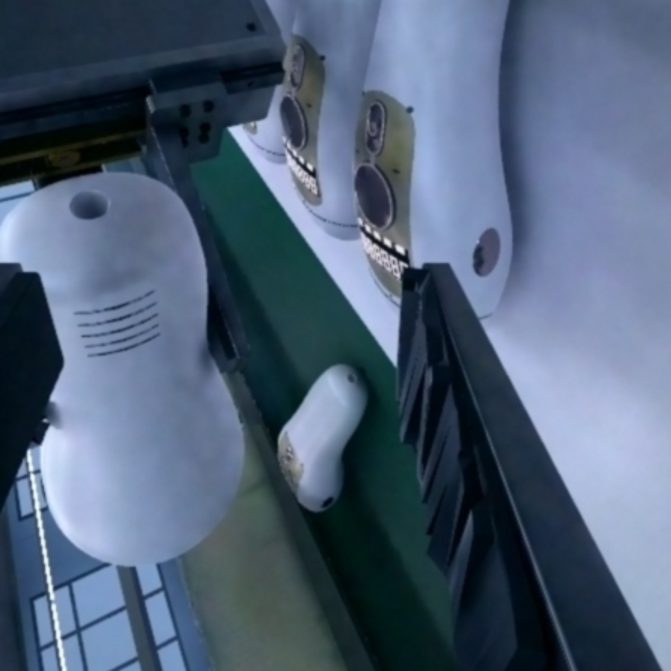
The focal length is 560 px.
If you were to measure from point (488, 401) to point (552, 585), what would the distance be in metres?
0.018

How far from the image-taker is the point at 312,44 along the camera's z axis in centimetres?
21.9

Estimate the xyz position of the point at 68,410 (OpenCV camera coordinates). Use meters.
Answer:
(-0.070, 0.017, 0.145)

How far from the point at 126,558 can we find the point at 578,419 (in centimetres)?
18.3

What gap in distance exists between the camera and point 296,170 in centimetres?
27.7

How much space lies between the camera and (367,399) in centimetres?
45.2

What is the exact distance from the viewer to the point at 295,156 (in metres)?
0.269

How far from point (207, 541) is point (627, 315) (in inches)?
19.31

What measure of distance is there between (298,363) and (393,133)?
0.402 metres

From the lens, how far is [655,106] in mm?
168

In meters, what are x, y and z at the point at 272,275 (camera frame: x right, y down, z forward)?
(-0.068, -0.070, 0.556)

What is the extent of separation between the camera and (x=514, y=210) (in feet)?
0.769

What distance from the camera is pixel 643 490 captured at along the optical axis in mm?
240

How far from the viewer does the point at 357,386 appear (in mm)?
427

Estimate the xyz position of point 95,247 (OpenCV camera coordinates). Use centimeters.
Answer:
(-4.3, -1.7, 9.5)

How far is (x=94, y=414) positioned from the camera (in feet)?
0.482
